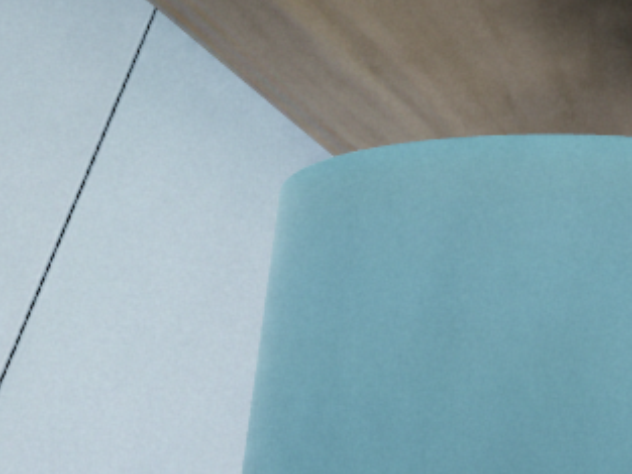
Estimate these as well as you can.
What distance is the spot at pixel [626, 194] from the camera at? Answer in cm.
4.8 cm.
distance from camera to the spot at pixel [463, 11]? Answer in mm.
296 mm.
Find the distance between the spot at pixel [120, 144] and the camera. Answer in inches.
18.1 in.
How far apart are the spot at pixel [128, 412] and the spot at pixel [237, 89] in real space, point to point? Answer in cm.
21.4 cm.
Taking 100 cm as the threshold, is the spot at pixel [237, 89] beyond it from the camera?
No.
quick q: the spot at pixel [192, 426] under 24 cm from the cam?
No.
